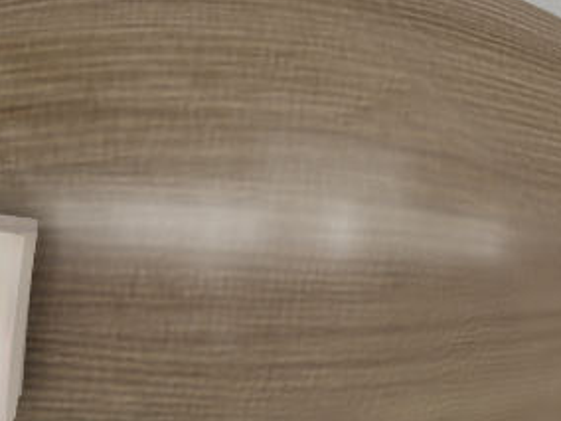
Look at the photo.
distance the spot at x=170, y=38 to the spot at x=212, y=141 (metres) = 0.036
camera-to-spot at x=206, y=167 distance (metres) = 0.139
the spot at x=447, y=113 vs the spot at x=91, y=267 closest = spot at x=91, y=267
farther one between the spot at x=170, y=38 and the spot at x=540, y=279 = spot at x=540, y=279
